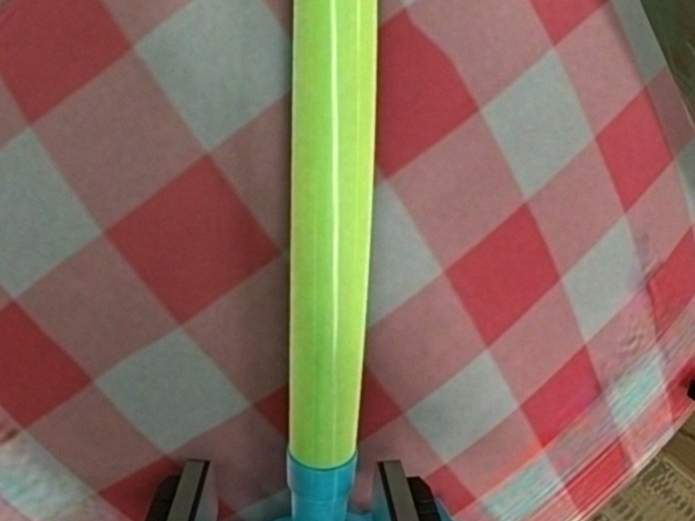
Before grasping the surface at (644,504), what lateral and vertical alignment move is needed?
Right: 31.6 cm, down: 22.7 cm

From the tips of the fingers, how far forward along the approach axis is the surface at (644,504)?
Roughly 15.7 cm

